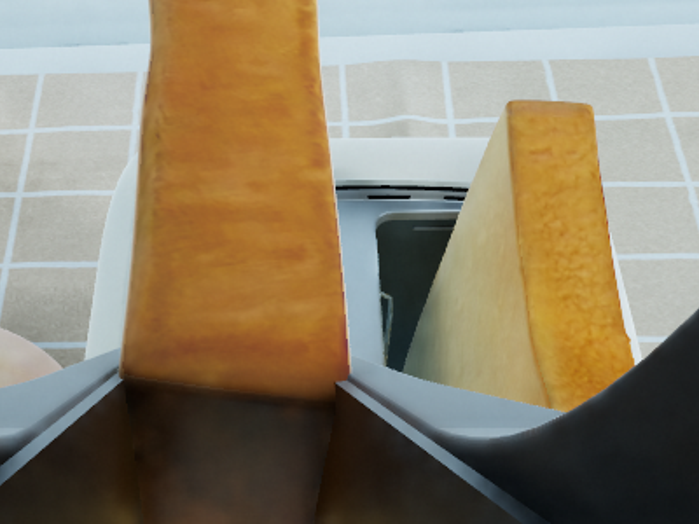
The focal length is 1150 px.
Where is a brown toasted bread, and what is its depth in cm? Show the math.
Pixel: (271, 238)
Endpoints: (134, 209), (337, 209)
Size in pixels = 337 - 134 = 203 px
Actual size ≈ 1.8 cm
Depth = focal length * actual size / size in pixels = 1150 * 1.8 / 203 = 10.2 cm
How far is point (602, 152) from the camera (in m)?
0.498
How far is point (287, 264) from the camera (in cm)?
9.5
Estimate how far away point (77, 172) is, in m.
0.512
